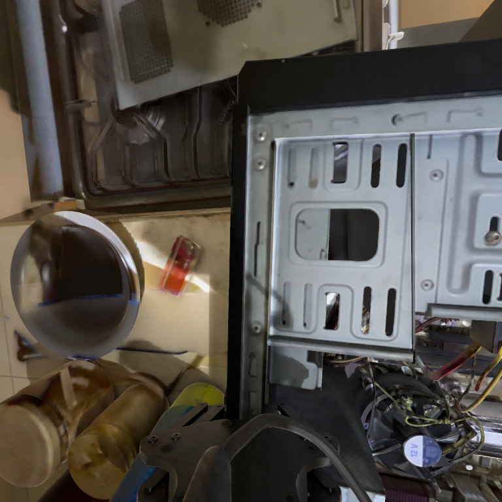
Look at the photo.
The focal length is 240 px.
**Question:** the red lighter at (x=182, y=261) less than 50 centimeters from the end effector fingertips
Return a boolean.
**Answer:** true

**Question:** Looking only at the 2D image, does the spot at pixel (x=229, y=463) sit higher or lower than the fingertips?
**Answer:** The spot at pixel (x=229, y=463) is lower in the 2D image.

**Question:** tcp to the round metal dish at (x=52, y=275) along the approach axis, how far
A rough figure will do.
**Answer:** Along the gripper's pointing direction, the round metal dish at (x=52, y=275) lies ahead of the fingertips by 18 centimeters.

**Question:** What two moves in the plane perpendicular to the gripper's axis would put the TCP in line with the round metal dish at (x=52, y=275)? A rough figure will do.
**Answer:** The sideways and vertical offset from the gripper's axis to the round metal dish at (x=52, y=275) is 30 centimeters to the left and 10 centimeters up.

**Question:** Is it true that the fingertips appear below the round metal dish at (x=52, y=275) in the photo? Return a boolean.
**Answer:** True.

